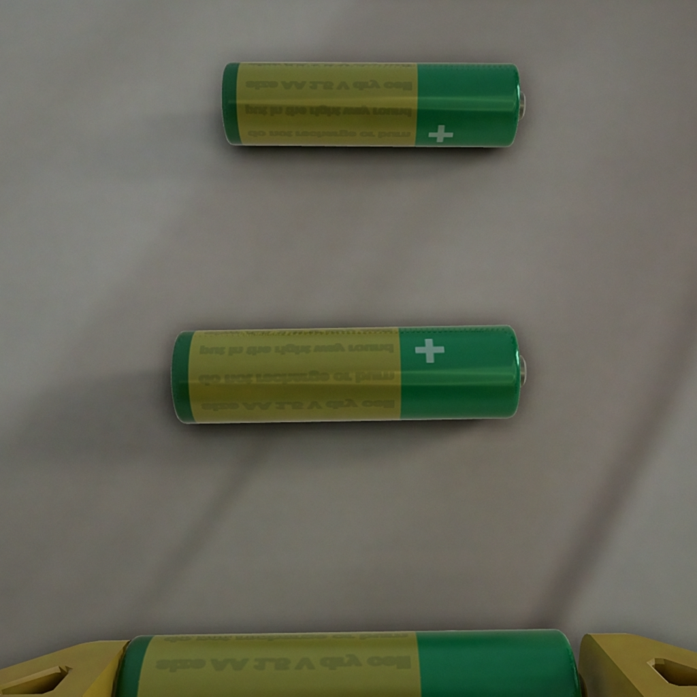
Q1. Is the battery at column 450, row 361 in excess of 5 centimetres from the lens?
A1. yes

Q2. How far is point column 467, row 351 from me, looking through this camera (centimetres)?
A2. 11.1 centimetres

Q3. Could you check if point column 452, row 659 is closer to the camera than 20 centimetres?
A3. yes

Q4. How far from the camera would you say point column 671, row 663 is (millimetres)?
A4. 80 millimetres

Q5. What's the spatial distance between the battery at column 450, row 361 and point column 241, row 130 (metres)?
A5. 0.054 metres

